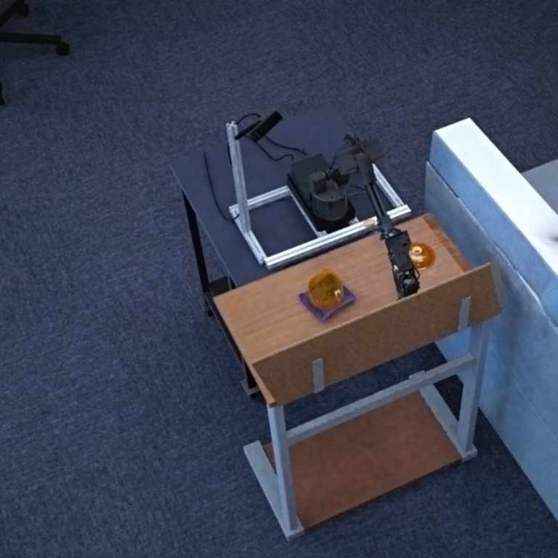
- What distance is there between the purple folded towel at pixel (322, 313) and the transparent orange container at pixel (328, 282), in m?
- 0.09 m
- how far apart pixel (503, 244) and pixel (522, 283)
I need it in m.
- 0.12 m
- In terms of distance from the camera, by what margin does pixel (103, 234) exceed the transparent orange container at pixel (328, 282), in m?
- 1.15 m
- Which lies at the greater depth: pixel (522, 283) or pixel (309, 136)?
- pixel (309, 136)
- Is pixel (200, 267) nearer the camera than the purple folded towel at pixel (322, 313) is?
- no
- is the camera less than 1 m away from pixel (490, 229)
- no
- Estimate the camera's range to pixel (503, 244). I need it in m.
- 2.45 m
